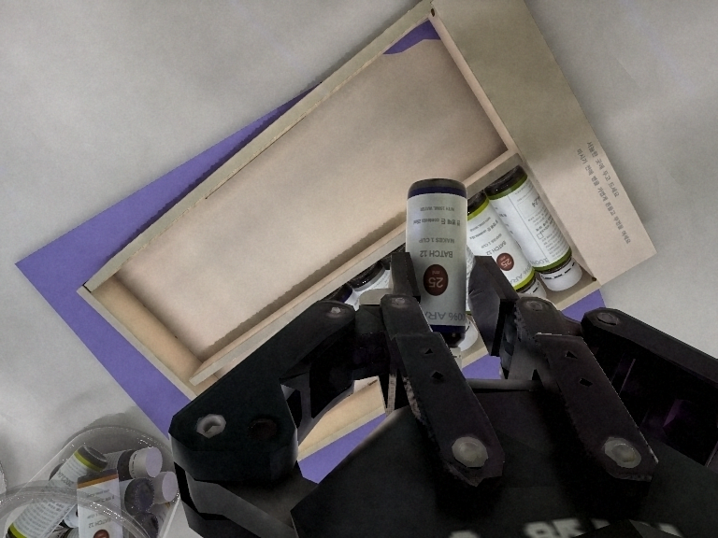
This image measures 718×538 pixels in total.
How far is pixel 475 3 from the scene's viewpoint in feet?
0.661

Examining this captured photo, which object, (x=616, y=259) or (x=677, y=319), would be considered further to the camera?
(x=677, y=319)

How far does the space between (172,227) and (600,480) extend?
0.259 m

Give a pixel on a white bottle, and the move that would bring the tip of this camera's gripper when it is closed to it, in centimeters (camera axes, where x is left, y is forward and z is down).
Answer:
(524, 221), offset (-6.1, 6.9, -2.9)

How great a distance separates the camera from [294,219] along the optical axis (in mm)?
267

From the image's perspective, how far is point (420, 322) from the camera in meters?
0.115

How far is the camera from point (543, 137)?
222 millimetres

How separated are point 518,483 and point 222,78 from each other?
0.796 feet

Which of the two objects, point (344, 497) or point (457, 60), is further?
point (457, 60)

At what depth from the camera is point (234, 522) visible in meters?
0.085

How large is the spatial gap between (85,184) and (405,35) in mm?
206

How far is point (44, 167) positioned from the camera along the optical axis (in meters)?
0.261

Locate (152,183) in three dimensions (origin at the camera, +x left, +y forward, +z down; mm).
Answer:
(123, 261, -51)

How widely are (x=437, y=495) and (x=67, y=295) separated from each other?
301 mm

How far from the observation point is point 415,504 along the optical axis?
0.069m

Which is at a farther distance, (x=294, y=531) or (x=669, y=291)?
(x=669, y=291)

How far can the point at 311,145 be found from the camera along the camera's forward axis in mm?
251

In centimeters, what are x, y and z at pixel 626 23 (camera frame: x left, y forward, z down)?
(-14.1, 22.9, -12.9)
